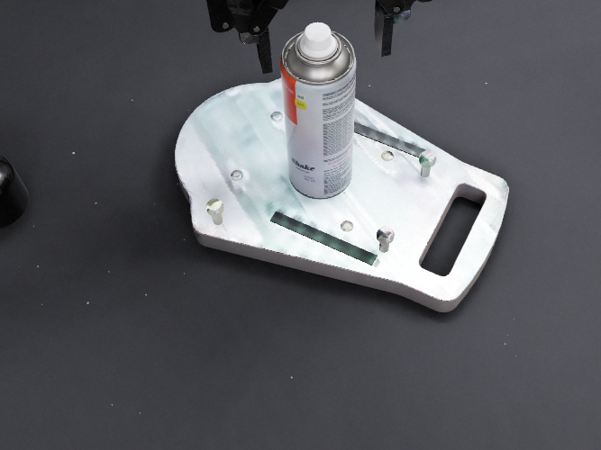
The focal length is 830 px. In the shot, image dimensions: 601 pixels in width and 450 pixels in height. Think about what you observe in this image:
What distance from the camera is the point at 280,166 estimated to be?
69.2 centimetres

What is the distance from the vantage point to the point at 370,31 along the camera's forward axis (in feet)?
2.61

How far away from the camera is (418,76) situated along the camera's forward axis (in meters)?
0.77

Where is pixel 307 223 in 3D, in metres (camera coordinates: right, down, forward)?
(0.006, -0.001, 0.662)

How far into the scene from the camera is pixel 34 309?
0.65 metres

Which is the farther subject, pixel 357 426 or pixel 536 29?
pixel 536 29

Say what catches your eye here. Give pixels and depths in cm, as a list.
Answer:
- mounting plate (250, 178): 68.6 cm

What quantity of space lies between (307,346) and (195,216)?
14.0 centimetres

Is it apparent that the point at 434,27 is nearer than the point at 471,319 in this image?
No

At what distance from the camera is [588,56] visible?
30.37 inches

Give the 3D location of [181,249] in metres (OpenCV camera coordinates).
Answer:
(-0.097, 0.020, 0.677)

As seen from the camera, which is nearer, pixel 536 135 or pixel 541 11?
pixel 536 135

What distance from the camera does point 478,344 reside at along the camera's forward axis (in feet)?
2.05

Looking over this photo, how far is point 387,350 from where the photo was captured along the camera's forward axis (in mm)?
625

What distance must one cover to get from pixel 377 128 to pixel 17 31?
373mm

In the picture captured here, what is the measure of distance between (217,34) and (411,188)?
0.26 m

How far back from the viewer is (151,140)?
73.6 cm

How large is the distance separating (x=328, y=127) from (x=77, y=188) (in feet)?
0.81
